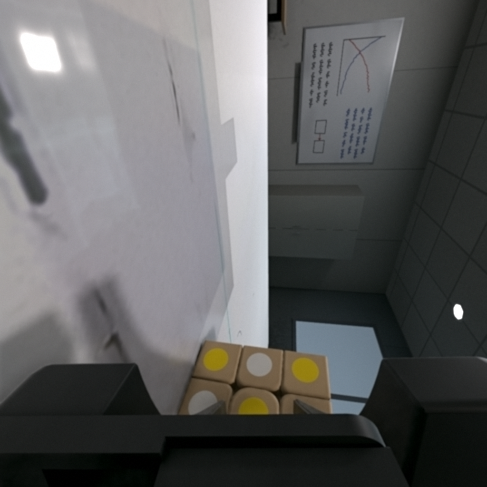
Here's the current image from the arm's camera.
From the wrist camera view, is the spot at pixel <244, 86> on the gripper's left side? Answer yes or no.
yes
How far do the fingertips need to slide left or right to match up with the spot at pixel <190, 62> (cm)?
Something like 4.2 centimeters to the left.
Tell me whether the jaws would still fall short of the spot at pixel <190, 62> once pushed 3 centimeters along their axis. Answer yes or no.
yes
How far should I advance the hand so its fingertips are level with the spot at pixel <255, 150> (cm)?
About 37.2 centimeters along the axis.
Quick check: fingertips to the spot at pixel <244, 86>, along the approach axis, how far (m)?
0.265 meters forward.
